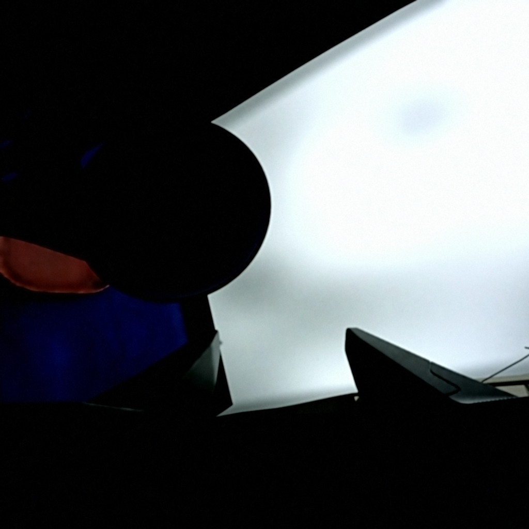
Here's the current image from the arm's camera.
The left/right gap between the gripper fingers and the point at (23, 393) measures 25.8 centimeters to the left.
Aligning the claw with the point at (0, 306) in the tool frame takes 28.8 centimeters to the left and 6.2 centimeters down.
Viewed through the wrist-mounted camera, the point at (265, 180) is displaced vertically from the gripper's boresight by 6.6 centimeters up.
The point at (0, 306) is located 34.8 centimeters from the end effector's fingertips.
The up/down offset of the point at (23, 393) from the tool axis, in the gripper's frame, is 14.8 centimeters down.
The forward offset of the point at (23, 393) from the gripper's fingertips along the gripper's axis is 15.7 centimeters.
